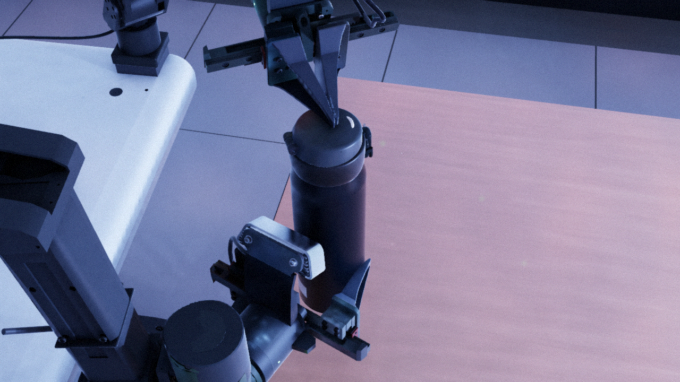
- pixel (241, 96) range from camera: 229.8 cm
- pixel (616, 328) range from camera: 87.1 cm
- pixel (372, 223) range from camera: 98.0 cm
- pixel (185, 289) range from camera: 184.0 cm
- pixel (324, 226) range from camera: 69.9 cm
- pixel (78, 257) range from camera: 54.5 cm
